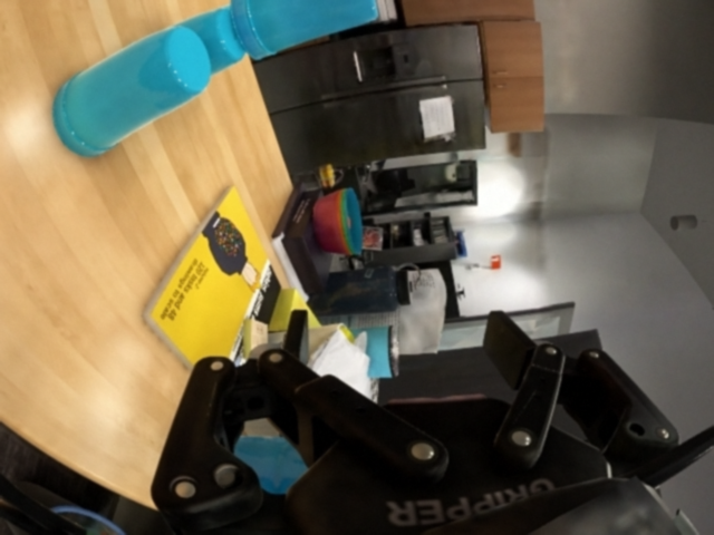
the yellow book at (x=192, y=307) depth from viewpoint: 0.32 metres
range to the dark rectangular block at (x=309, y=258): 0.57 metres
the light blue cup at (x=153, y=91) observed depth: 0.17 metres
nearer to lens (the point at (x=325, y=215) / the point at (x=158, y=290)): the point at (x=158, y=290)
point-to-point distance the dark rectangular block at (x=309, y=258)–the point at (x=135, y=498): 0.44 metres
